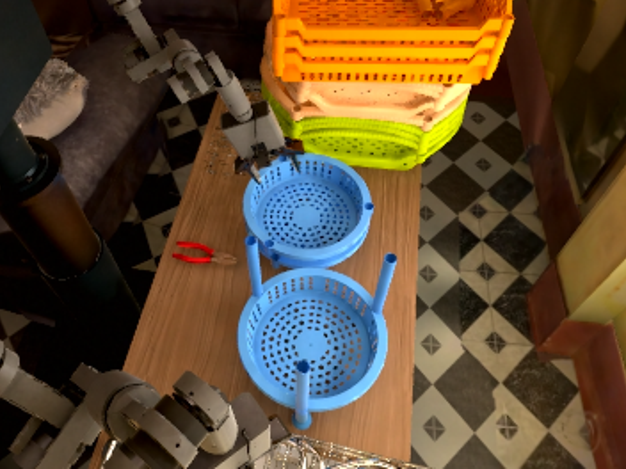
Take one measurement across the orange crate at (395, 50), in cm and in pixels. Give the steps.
Actual size ≈ 44.0 cm
Edges: (272, 47), (503, 49)
Apparent size = sqrt((503 - 272)^2 + (49 - 47)^2) = 231 px
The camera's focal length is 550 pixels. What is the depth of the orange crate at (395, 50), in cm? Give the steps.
Depth = focal length * actual size / apparent size = 550 * 44.0 / 231 = 104.8 cm
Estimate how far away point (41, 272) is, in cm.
118.8
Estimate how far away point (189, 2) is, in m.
2.427
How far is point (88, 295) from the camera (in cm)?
124.0
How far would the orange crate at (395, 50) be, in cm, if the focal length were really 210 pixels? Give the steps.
Depth = focal length * actual size / apparent size = 210 * 44.0 / 231 = 40.0 cm
